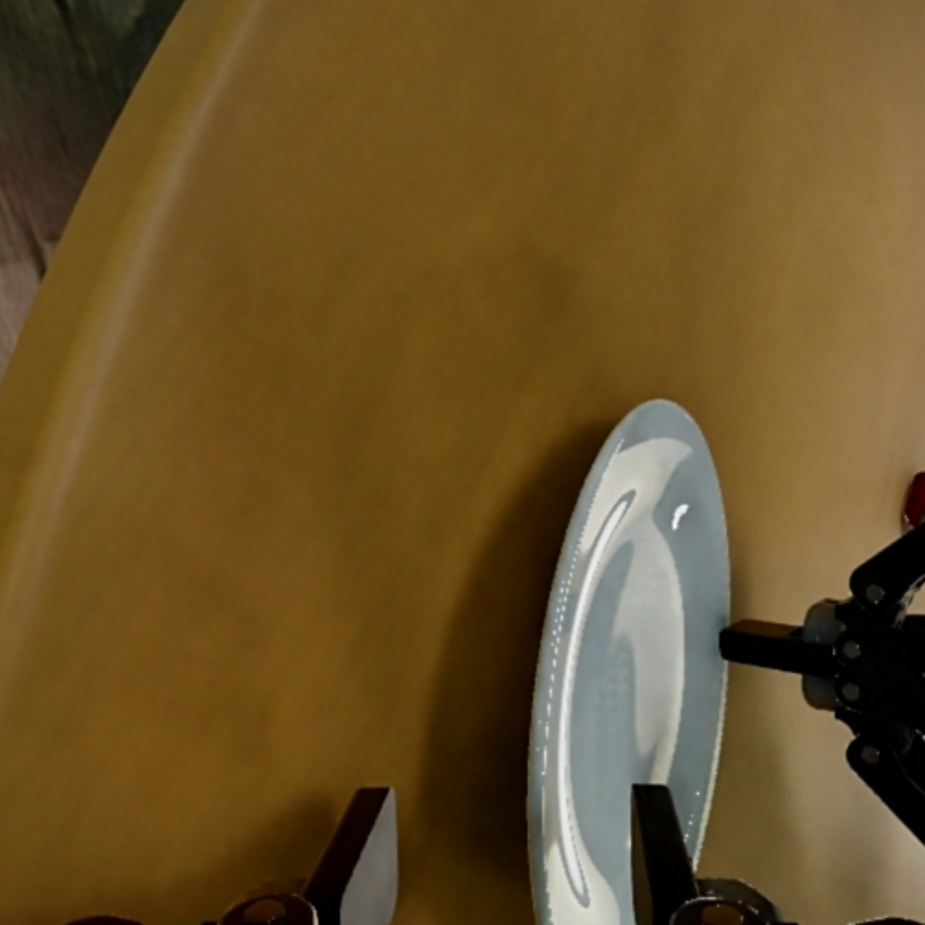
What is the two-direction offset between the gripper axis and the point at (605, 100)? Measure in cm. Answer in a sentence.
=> In the gripper frame, pointing the fingers straight at the point at (605, 100) calls for a shift of 1.9 centimetres to the right and 15.5 centimetres up.
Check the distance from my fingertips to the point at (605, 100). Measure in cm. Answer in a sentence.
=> Measured at the fingertips, my distance to the point at (605, 100) is 18.3 centimetres.
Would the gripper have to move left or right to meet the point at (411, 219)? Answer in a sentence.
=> The lateral correction needed for the point at (411, 219) is to the left.
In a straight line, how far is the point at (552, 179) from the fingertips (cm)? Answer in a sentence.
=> From the fingertips, the distance to the point at (552, 179) comes to 15.0 centimetres.
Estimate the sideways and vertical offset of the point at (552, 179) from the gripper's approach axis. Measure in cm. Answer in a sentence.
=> The in-plane displacement from the gripper axis to the point at (552, 179) amounts to 0.6 centimetres to the right and 13.0 centimetres up.
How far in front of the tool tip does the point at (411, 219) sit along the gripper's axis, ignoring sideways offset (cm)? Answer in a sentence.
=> The approach depth from the fingertips to the point at (411, 219) is about 3.2 centimetres.
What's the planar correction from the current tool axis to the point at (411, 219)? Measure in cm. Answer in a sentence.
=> To line the gripper up with the point at (411, 219) in its own frame, it should move 2.2 centimetres to the left and 11.3 centimetres up.
